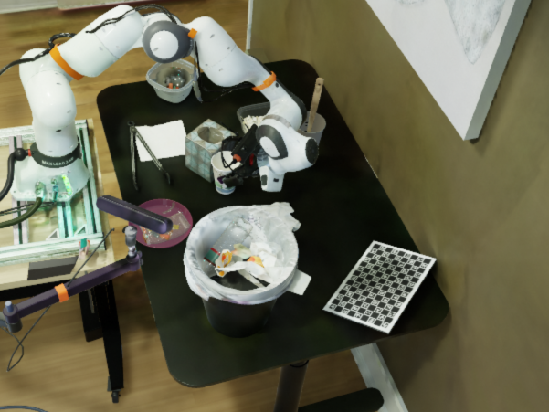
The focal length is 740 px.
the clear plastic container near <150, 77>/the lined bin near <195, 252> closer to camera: The lined bin.
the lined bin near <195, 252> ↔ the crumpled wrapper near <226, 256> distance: 8 cm.
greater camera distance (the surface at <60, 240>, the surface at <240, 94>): The surface at <240, 94>.
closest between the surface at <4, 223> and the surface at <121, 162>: The surface at <4, 223>.
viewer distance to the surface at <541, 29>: 149 cm.
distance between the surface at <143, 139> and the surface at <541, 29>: 133 cm.
